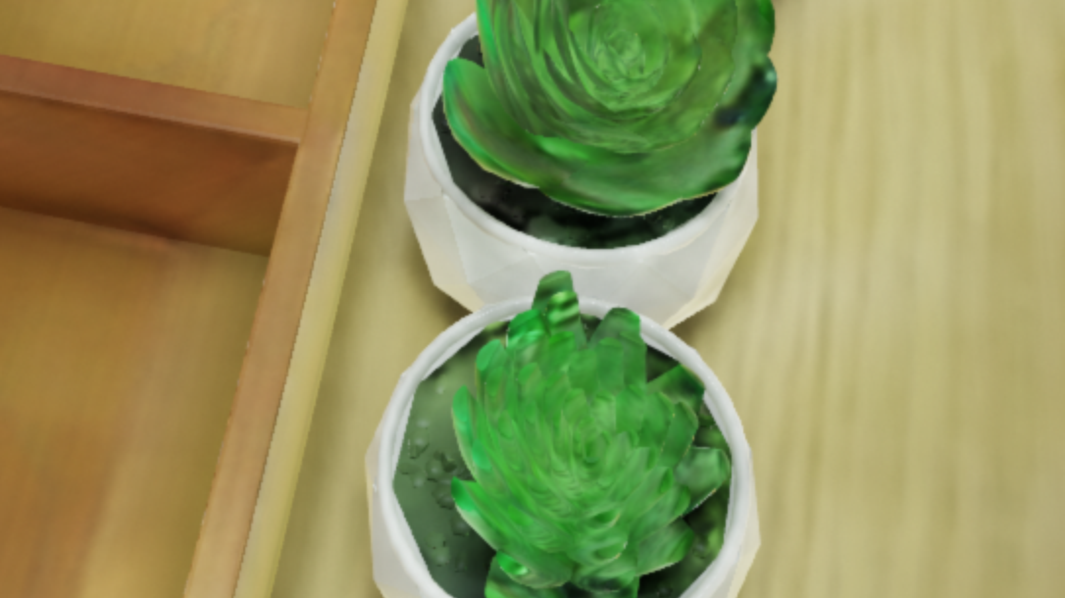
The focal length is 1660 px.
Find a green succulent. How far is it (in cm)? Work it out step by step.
Position in the image: (597, 89)
Edge pixels: (420, 89), (762, 117)
Span in pixels = sqrt((762 - 420)^2 + (117 - 89)^2) = 343 px
Real span ≈ 5.7 cm
Distance from the camera = focal length * real span / span in pixels = 1660 * 5.7 / 343 = 27.6 cm
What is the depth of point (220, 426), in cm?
29.2
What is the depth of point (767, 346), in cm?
31.1
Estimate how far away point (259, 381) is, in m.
0.249
